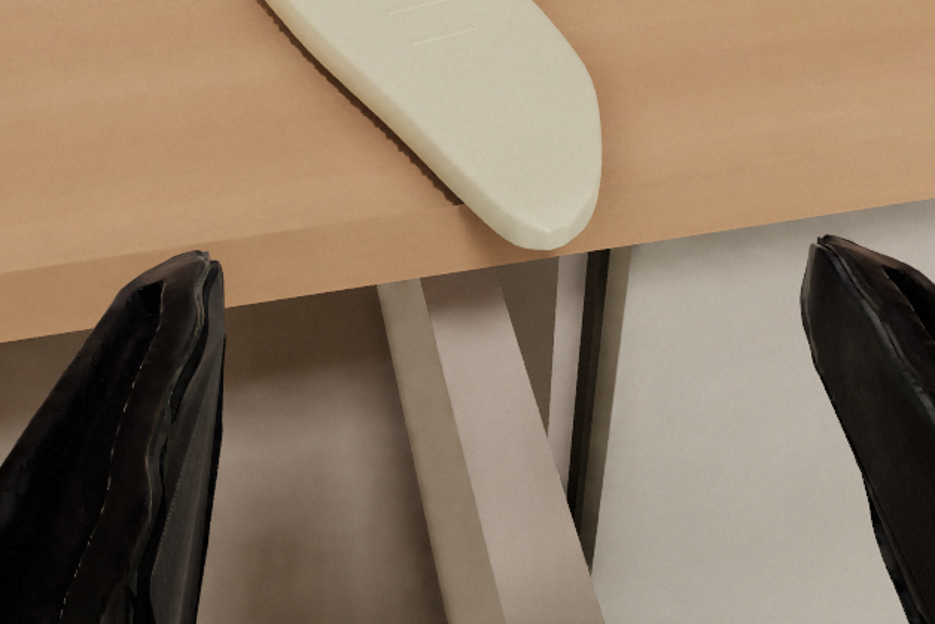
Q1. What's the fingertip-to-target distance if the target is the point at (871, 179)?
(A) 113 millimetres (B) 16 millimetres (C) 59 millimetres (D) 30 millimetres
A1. A

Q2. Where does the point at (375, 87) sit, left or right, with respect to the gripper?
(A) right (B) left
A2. B

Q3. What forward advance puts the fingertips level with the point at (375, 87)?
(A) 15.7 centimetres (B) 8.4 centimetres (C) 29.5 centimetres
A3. B

